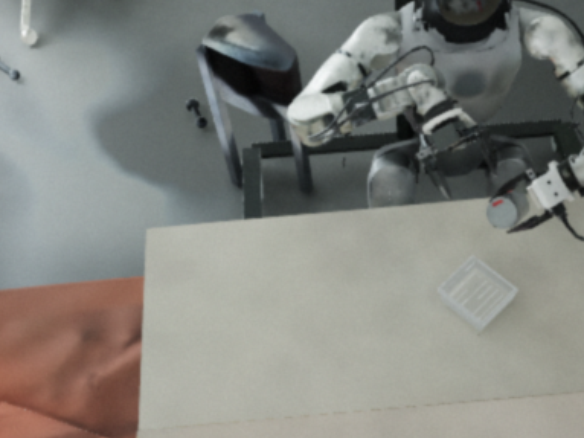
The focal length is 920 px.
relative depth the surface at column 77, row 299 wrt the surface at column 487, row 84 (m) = 1.0
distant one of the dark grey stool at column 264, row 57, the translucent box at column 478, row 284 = dark grey stool
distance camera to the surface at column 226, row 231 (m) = 1.7
